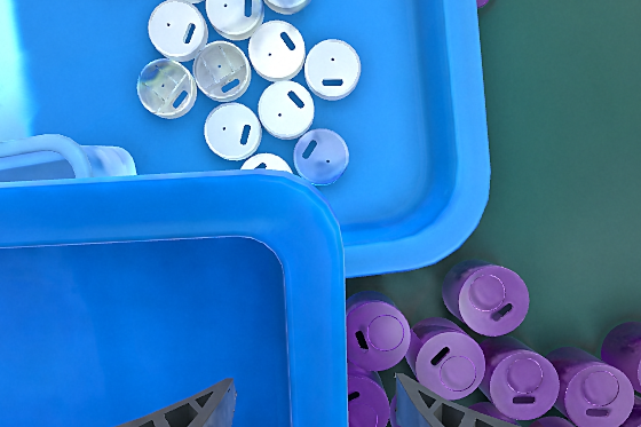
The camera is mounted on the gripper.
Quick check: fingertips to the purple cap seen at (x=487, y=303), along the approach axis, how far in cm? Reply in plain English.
The purple cap seen at (x=487, y=303) lies ahead of the gripper tips, along the gripper axis, by 10.3cm.

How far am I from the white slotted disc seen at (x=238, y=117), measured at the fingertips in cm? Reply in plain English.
The white slotted disc seen at (x=238, y=117) sits 15.0cm from the gripper's fingertips.

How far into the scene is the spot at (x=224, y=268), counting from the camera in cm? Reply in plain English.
From the look of it, the spot at (x=224, y=268) is 16.9cm from the camera.

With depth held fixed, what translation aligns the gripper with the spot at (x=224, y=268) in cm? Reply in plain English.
For a straight-on approach to the spot at (x=224, y=268), shift the end effector 2.6cm left and 1.6cm up.

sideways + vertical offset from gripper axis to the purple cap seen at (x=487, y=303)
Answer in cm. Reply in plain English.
Aligning the claw with the purple cap seen at (x=487, y=303) in the gripper's own frame takes 6.6cm right and 1.2cm down.

